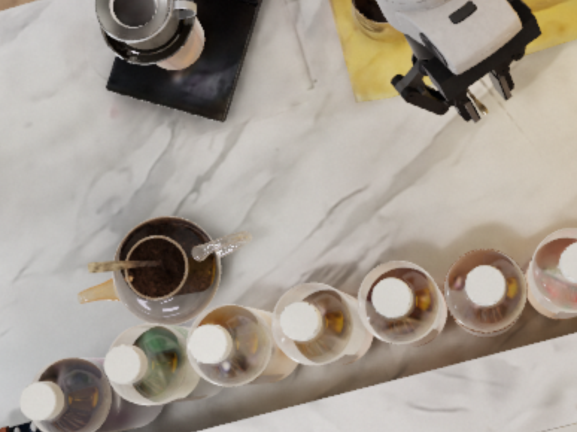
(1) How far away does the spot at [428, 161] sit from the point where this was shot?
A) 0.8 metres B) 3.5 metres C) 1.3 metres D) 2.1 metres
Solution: C) 1.3 metres
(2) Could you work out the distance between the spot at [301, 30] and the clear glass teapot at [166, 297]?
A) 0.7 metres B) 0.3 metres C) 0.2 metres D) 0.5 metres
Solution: B) 0.3 metres
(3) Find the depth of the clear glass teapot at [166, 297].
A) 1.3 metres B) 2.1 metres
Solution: A) 1.3 metres
